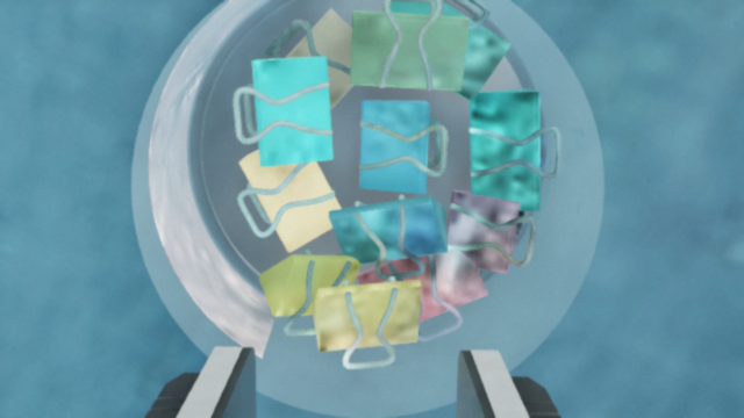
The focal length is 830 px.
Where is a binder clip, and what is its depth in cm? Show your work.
Position in the image: (377, 304)
Edges: (313, 322), (419, 314)
Apparent size = √((419 - 313)² + (322 - 314)²) = 106 px
True size ≈ 2.7 cm
Distance = focal length × true size / apparent size = 830 × 2.7 / 106 = 21.1 cm
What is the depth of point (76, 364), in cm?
25.0
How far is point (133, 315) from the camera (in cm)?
24.7
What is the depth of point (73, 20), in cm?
23.0
